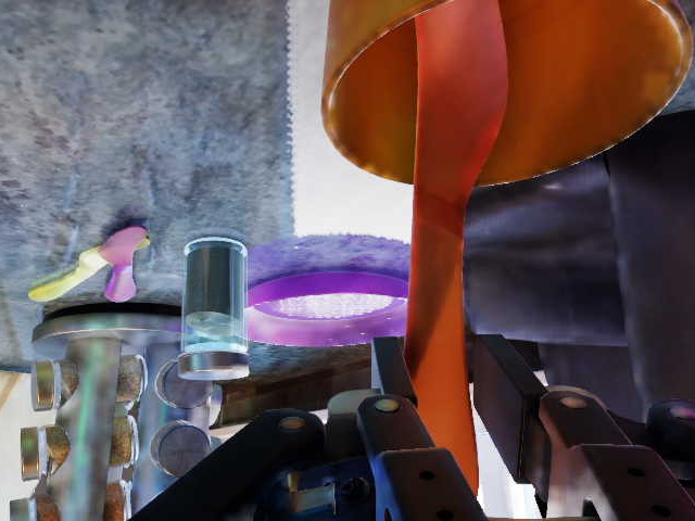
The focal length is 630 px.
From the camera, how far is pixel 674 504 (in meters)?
0.086

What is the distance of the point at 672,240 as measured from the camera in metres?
0.302

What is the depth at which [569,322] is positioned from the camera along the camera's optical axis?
463 millimetres

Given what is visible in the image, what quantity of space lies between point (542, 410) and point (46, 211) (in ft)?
1.098

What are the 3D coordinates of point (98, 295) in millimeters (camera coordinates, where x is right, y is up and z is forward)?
(-213, -30, 531)

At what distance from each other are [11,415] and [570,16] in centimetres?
80.4

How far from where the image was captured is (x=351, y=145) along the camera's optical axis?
0.157m

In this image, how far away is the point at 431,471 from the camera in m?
0.093

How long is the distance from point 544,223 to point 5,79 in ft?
0.977

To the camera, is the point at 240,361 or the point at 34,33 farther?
the point at 240,361

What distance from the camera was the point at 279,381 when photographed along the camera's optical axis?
3.249 ft

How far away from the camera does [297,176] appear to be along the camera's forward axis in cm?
34.6

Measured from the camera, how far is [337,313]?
2.007 feet

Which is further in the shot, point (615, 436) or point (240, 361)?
point (240, 361)

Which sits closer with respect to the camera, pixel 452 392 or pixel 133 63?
pixel 452 392

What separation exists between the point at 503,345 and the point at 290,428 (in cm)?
6.6

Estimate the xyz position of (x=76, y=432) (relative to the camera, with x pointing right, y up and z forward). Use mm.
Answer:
(-229, -146, 526)
